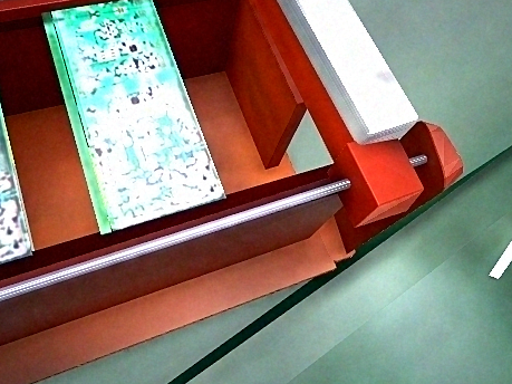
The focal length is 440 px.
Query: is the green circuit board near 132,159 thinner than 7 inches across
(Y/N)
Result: Y.
